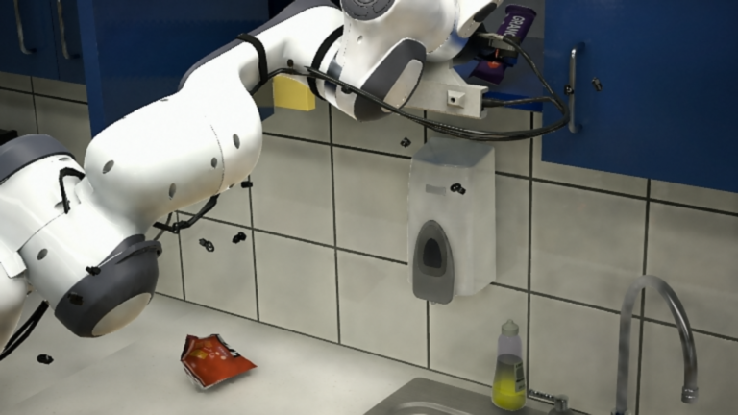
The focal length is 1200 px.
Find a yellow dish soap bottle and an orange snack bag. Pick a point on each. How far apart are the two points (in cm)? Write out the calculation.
Yellow dish soap bottle: pixel (504, 376), depth: about 203.9 cm
Orange snack bag: pixel (219, 363), depth: about 217.2 cm
Difference in the image plane: about 50.1 cm
Depth difference = 217.2 - 203.9 = 13.3 cm
Total distance = sqrt(difference in the image plane^2 + depth difference^2) = sqrt(50.1^2 + 13.3^2) = 51.8 cm
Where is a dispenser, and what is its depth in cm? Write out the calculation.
Position in the image: (425, 281)
Edge pixels: (433, 220), (433, 304)
Size in the image = 304 - 220 = 84 px
True size: about 14.7 cm
Depth = focal length * true size / size in the image = 1200 * 14.7 / 84 = 210.0 cm
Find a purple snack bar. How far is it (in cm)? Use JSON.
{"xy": [520, 17], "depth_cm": 162.3}
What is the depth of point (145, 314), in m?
2.486
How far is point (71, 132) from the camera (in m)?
2.589
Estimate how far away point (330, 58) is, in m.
1.347
